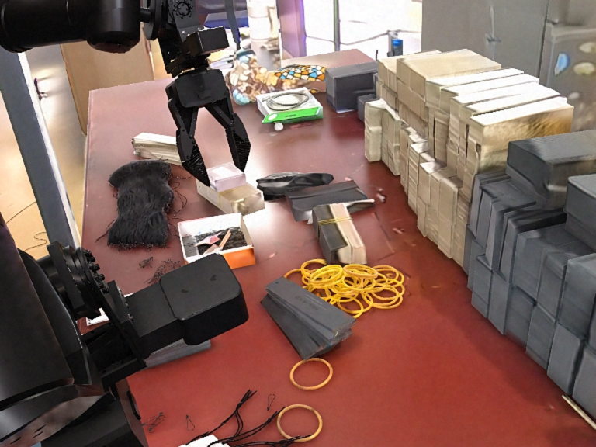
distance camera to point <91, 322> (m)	0.78
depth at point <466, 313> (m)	0.75
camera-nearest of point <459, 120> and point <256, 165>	point <459, 120>
